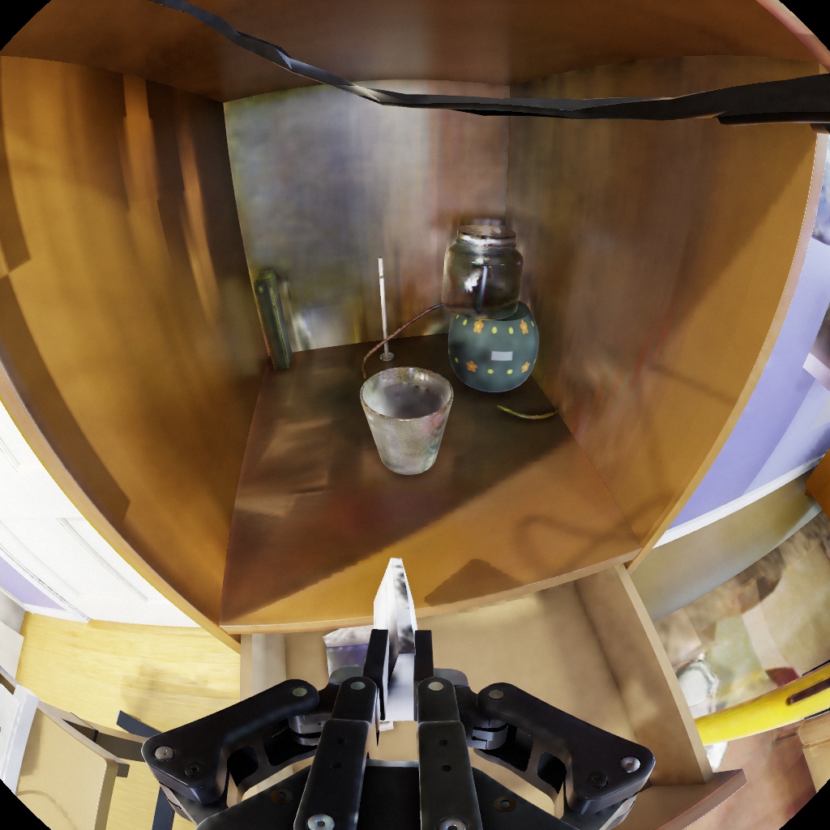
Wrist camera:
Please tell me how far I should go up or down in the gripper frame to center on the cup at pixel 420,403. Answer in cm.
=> Up 12 cm.
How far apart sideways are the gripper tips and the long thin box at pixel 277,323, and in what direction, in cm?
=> Left 16 cm.
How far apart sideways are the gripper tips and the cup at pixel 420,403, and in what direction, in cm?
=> Right 1 cm.
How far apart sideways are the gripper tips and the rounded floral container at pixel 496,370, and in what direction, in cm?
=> Right 9 cm.
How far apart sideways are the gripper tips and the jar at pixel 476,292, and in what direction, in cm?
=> Right 6 cm.
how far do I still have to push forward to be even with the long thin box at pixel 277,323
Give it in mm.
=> 288 mm.
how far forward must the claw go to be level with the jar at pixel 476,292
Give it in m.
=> 0.20 m.
